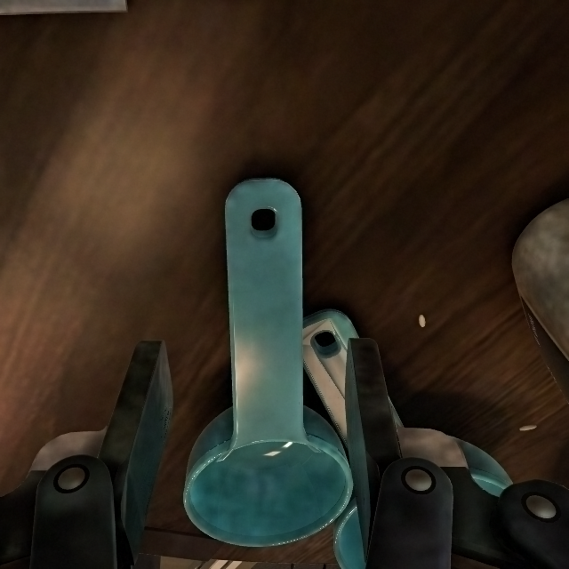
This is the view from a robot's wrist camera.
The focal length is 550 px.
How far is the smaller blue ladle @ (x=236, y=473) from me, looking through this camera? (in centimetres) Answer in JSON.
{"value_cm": 22.8}

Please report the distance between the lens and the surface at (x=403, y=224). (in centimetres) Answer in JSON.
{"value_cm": 16.9}

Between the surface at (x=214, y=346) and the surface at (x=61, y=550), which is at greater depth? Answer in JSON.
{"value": "surface at (x=214, y=346)"}

